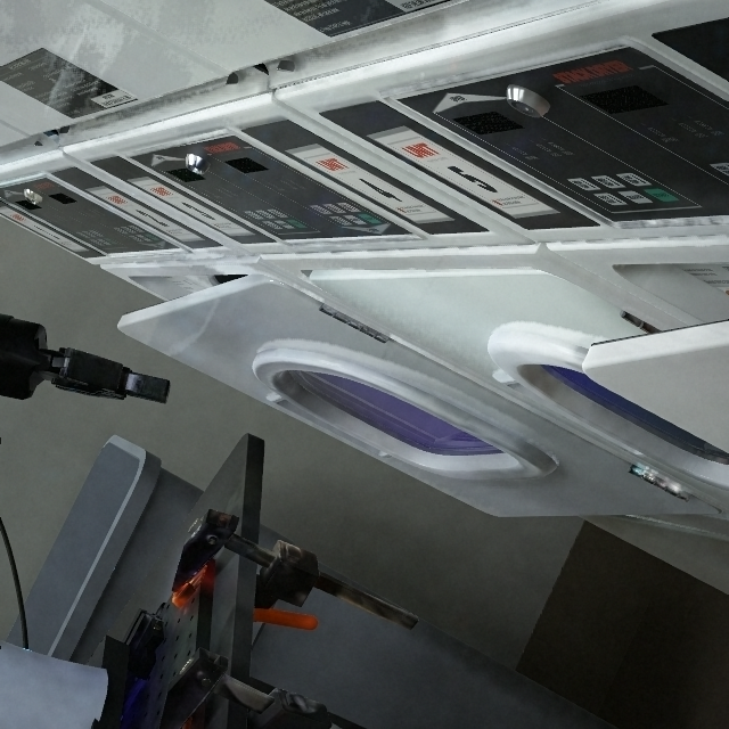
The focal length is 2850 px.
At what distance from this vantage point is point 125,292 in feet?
11.461

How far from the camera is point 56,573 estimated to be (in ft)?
11.100

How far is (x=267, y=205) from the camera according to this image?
1997 millimetres

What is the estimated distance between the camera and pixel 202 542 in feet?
8.014

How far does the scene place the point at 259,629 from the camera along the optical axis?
10.452 ft

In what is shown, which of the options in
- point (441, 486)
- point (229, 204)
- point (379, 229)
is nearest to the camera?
point (379, 229)

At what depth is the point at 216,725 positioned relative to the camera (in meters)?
2.282

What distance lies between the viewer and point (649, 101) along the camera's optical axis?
1.190m

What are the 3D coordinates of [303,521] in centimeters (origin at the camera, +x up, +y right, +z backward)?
(-19.6, -7.6, -356.1)

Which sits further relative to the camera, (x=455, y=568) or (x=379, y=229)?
(x=455, y=568)

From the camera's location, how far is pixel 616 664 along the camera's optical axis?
367.4 cm

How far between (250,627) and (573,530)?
1.331m

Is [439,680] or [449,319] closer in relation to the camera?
[449,319]

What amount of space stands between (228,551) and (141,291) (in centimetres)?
104.9

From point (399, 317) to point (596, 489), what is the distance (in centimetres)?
48.5

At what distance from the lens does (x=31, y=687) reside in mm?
2394

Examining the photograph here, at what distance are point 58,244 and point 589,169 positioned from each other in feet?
5.220

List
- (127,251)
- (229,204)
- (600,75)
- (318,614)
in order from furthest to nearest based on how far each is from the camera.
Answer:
(318,614)
(127,251)
(229,204)
(600,75)

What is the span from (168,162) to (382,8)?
0.779 m

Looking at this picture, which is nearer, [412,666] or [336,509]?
[412,666]

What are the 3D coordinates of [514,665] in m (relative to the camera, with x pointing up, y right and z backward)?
(-0.385, 0.192, -3.641)

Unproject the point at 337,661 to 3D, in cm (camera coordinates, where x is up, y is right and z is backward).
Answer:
(-33.6, -3.0, -321.9)

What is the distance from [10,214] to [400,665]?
0.742 meters
